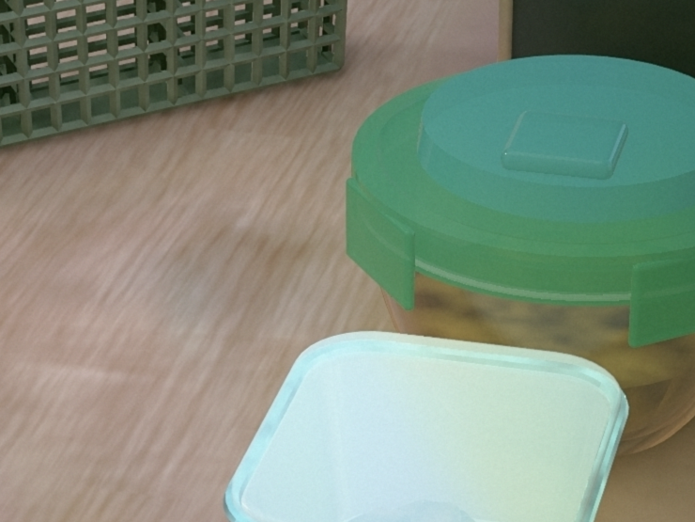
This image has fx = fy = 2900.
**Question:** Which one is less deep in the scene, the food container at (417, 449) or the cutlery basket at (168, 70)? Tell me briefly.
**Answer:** The food container is in front.

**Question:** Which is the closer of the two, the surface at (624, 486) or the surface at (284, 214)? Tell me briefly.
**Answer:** The surface at (624, 486) is closer to the camera.

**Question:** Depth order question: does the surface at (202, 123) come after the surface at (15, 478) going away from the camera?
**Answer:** yep

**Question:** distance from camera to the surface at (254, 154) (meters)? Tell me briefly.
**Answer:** I'd say 1.30 m.

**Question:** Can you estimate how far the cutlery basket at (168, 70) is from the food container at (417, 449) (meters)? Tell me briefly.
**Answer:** Just about 0.43 m.

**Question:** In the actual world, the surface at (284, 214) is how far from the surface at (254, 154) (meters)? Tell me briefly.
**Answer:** Approximately 0.06 m.

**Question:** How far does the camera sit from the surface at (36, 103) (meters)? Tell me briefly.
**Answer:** 1.31 m or so.

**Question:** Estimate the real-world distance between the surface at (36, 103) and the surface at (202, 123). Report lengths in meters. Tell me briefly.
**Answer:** Straight line: 0.08 m.

